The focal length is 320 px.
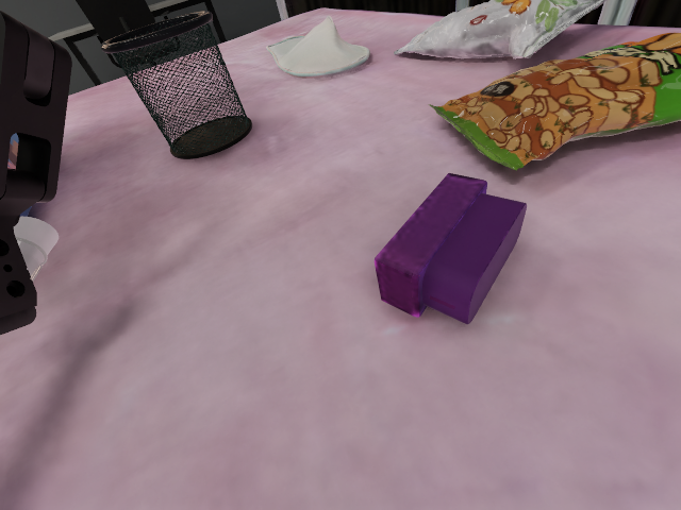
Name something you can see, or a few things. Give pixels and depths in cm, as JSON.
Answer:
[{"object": "black mesh holder", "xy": [112, 47], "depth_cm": 23.1}, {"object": "white snack bag", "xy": [477, 40], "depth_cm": 30.5}, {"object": "purple block", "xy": [444, 228], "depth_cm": 12.6}]

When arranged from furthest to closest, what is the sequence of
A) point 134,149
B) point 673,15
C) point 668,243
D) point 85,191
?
1. point 673,15
2. point 134,149
3. point 85,191
4. point 668,243

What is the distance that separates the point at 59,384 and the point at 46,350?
0.096 feet

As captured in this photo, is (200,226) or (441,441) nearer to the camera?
(441,441)

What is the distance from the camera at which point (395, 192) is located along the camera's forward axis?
19.7 centimetres

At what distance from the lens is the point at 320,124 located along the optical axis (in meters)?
0.29

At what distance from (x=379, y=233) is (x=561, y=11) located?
25.8 centimetres

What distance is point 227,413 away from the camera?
0.12m

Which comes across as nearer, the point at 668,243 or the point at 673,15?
the point at 668,243

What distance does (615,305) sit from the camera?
119 millimetres

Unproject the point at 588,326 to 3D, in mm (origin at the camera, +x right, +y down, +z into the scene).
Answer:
(91, 26, 116)

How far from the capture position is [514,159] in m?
0.17

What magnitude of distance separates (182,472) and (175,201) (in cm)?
19.5

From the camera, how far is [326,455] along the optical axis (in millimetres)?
104

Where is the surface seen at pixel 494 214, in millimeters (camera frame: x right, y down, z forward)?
(62, -16, 128)

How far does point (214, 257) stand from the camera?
188 mm

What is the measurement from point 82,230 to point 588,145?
1.163ft

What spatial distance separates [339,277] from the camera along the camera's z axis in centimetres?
15.7
